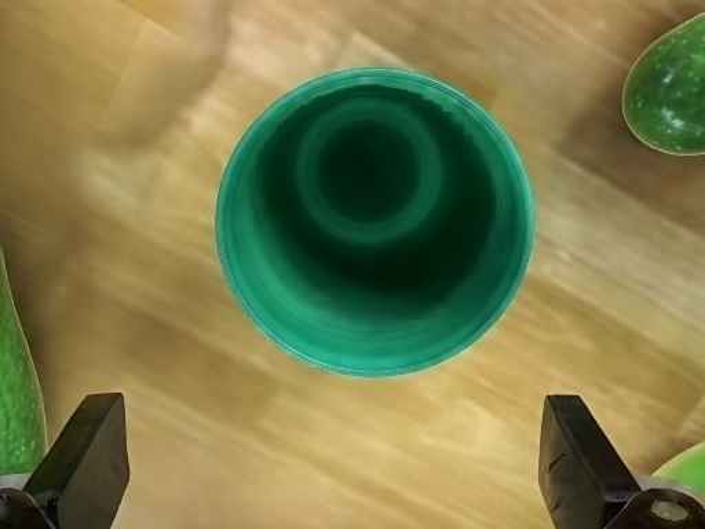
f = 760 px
How much distance separates the camera from the dark green cup at (375, 278)?
=> Roughly 0.238 meters.
How much distance separates the camera from pixel (495, 42)?
=> Roughly 0.245 meters.
How much distance separates the camera from pixel (550, 449)?
=> Roughly 0.145 meters.
